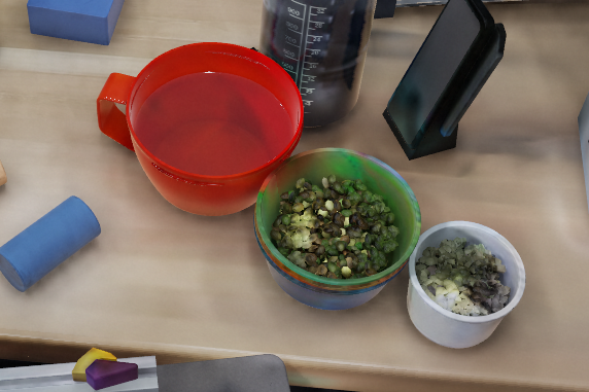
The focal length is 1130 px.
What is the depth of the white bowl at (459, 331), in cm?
84.3
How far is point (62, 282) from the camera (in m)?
0.870
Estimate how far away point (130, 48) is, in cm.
103.1
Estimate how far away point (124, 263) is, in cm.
88.2
